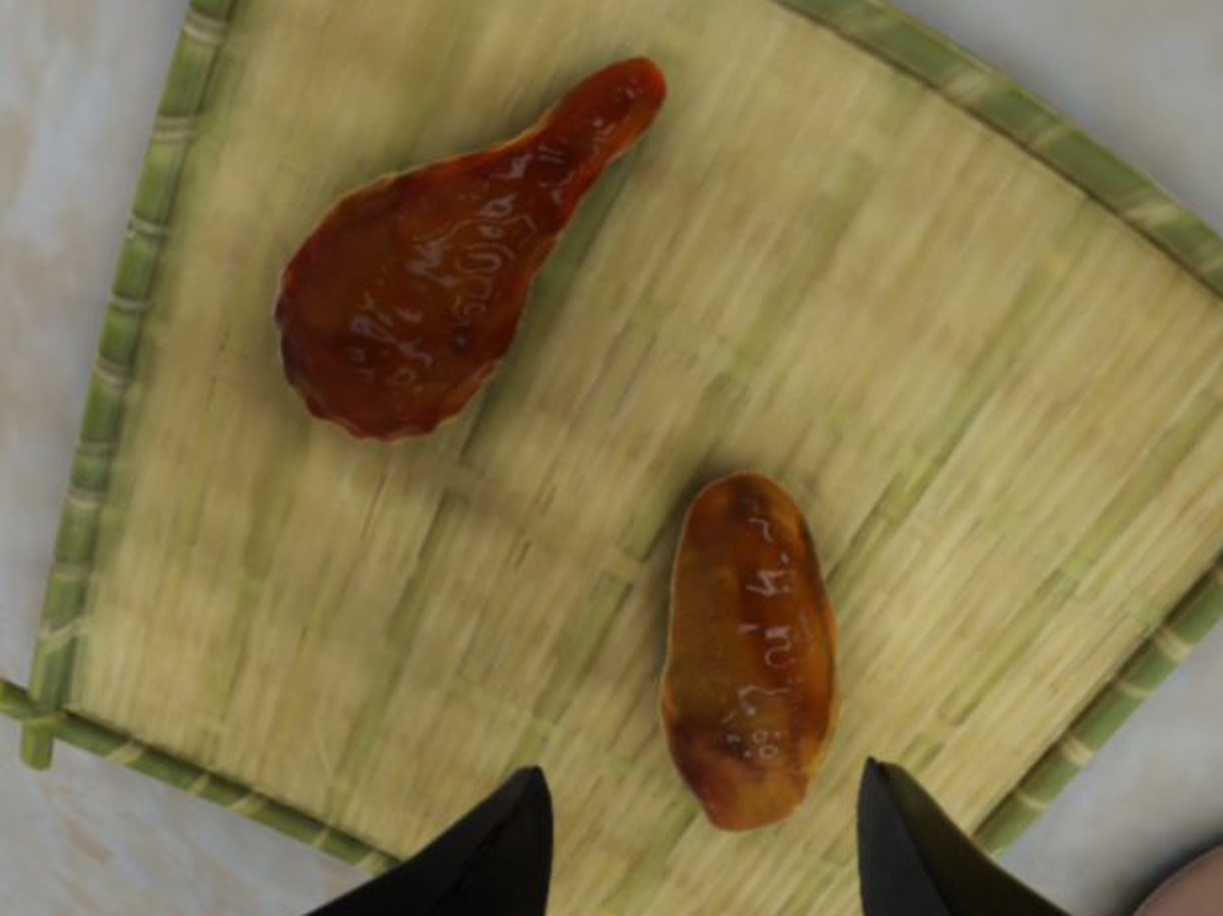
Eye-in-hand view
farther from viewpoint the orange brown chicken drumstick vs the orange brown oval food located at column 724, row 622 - the orange brown oval food
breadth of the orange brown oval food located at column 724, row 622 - 1.1 inches
